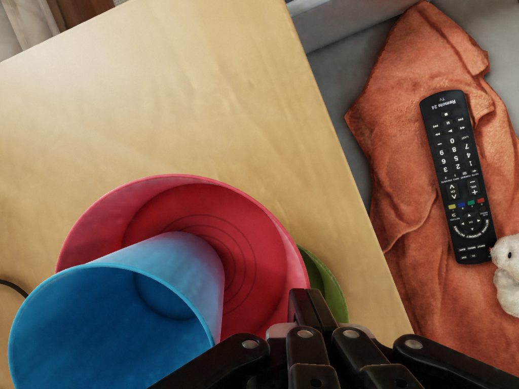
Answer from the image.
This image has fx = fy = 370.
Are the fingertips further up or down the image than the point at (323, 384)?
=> up
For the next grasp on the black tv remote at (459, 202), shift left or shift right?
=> right
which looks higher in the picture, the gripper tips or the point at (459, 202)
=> the point at (459, 202)
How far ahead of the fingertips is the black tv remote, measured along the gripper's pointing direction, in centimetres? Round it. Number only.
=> 27
